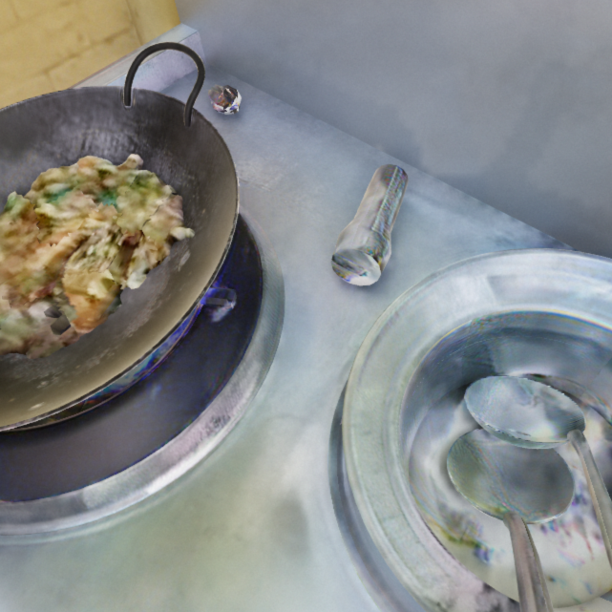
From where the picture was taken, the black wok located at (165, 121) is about 52cm away.
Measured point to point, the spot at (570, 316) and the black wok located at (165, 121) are 41cm apart.
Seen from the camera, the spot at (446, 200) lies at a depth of 60cm.
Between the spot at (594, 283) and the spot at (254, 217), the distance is 35cm.
